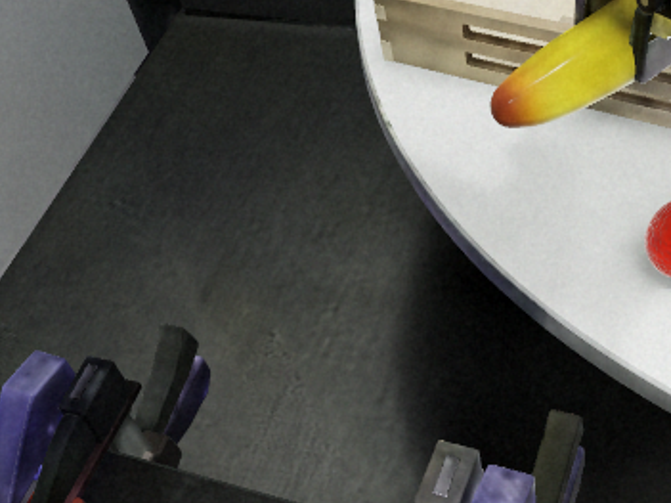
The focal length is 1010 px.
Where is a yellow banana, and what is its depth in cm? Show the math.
Location: (566, 73)
Opposite edges: (555, 38), (598, 101)
Size in pixels = sqrt((598 - 555)^2 + (101 - 38)^2) = 76 px
Real size ≈ 3.3 cm
Depth = focal length * real size / size in pixels = 1010 * 3.3 / 76 = 43.9 cm
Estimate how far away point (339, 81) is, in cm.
181.1
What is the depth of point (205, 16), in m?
2.006
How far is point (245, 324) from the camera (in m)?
1.552
